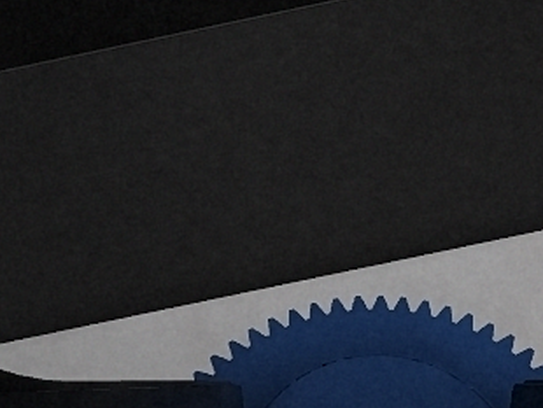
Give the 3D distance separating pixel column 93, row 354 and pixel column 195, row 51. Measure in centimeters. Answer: About 11 centimeters.
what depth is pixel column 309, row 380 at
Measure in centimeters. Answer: About 11 centimeters.
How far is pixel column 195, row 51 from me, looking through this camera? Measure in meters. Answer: About 0.29 meters.
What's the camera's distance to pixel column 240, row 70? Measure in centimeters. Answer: About 28 centimeters.
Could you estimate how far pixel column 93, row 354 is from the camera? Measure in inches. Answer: About 9 inches.
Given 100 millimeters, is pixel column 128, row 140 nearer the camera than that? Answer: No.
